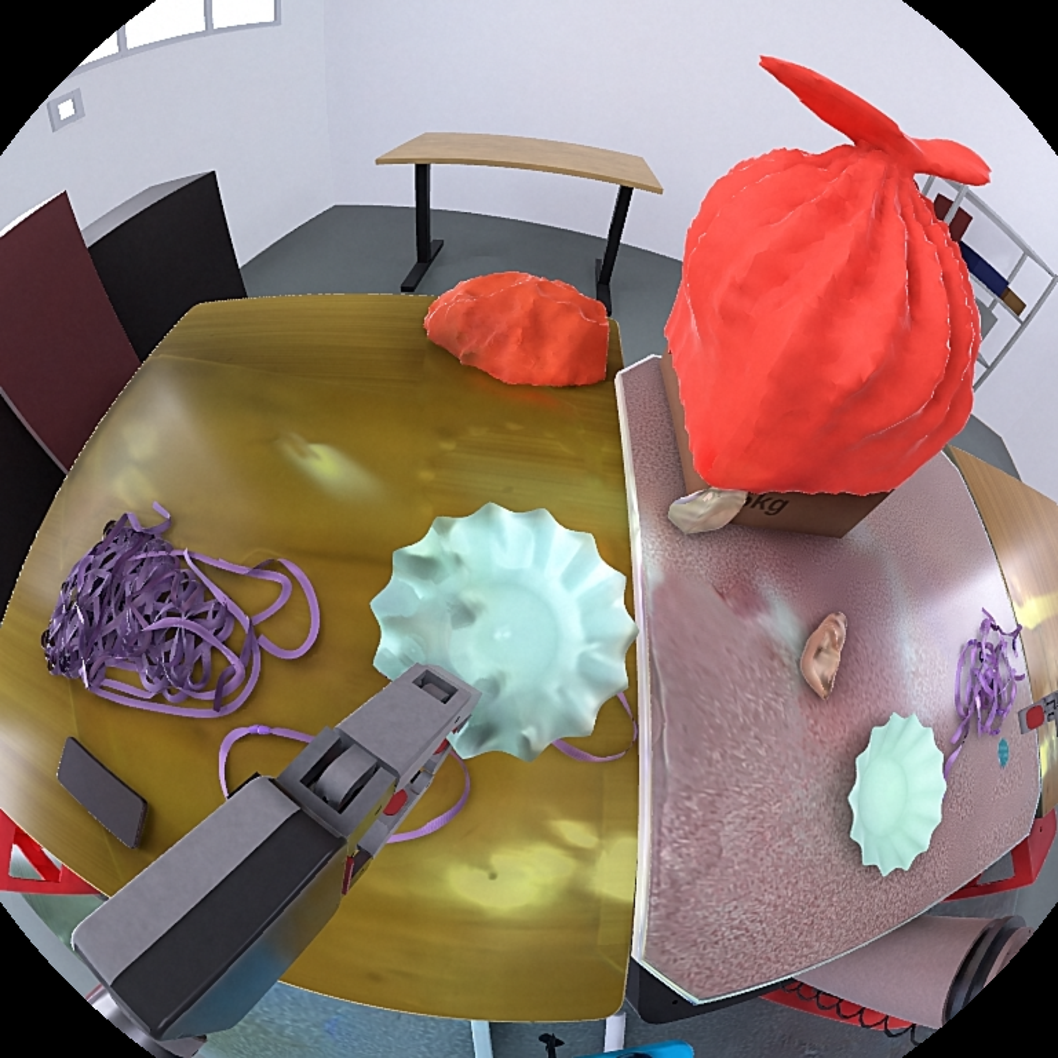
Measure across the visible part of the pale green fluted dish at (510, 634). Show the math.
Real span ~ 18.1 cm
Edge pixels: (424, 537), (594, 719)
Span in pixels = sqrt((594 - 424)**2 + (719 - 537)**2) = 249 px
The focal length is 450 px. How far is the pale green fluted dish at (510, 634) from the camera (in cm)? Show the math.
Distance = focal length * real span / span in pixels = 450 * 18.1 / 249 = 32.7 cm
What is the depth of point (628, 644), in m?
0.310
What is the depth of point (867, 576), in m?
0.487
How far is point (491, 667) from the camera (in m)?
0.320
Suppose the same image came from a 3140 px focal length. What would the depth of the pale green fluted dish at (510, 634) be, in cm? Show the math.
Distance = focal length * real span / span in pixels = 3140 * 18.1 / 249 = 228.2 cm
